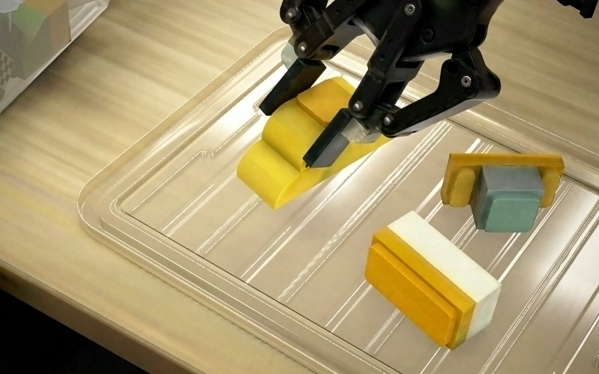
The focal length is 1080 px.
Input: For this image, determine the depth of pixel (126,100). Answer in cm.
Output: 66.5 centimeters
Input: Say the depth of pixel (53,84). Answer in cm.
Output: 67.2 centimeters
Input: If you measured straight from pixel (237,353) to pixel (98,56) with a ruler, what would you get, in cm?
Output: 25.0 centimeters
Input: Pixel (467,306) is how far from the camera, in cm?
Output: 52.3 centimeters
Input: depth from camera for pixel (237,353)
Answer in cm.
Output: 53.7 centimeters
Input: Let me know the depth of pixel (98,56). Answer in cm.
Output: 69.4 centimeters
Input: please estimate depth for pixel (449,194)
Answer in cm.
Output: 60.9 centimeters
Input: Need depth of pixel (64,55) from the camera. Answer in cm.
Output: 69.3 centimeters
